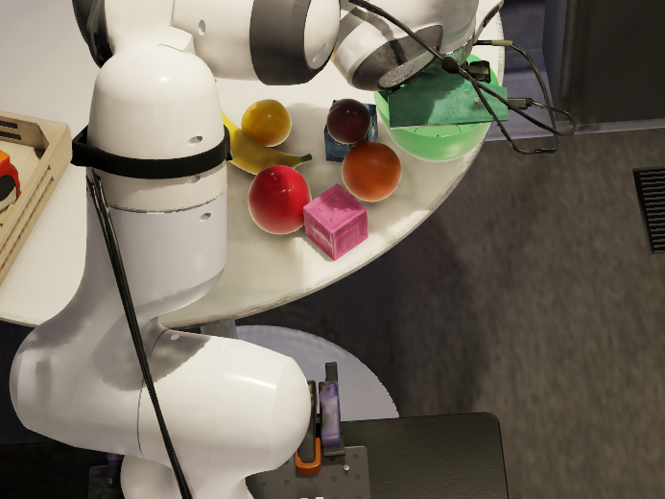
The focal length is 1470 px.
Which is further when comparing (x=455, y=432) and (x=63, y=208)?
(x=63, y=208)

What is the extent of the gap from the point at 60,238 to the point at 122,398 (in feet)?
1.959

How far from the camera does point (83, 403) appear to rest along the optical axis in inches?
47.03

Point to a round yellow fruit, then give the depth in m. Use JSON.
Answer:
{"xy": [275, 129], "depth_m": 1.788}

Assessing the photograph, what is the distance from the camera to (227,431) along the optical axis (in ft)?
3.865

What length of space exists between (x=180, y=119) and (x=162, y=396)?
0.237 metres

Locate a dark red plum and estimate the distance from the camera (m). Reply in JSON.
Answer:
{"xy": [353, 129], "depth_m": 1.720}

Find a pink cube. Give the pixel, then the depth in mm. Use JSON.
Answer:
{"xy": [334, 211], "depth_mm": 1687}

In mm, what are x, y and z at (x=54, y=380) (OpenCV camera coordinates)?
(-226, 106, 1199)

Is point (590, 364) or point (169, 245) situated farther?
point (590, 364)

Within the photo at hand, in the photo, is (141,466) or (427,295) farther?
(427,295)

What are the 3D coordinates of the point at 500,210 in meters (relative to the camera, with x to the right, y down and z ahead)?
(0.357, -0.083, 3.120)

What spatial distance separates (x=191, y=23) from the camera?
1120 mm

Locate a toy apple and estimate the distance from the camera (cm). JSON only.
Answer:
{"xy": [269, 207], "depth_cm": 168.9}

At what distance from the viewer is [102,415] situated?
119.6 centimetres

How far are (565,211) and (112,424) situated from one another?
2.038 metres

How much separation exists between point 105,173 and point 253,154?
67.1 cm

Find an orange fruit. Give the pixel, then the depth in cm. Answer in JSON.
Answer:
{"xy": [376, 183], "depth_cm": 171.0}

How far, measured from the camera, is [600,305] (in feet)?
9.684

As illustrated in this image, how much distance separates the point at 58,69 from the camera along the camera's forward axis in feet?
6.333

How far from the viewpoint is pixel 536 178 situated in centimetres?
317.1

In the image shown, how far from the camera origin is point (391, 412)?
281.2 centimetres
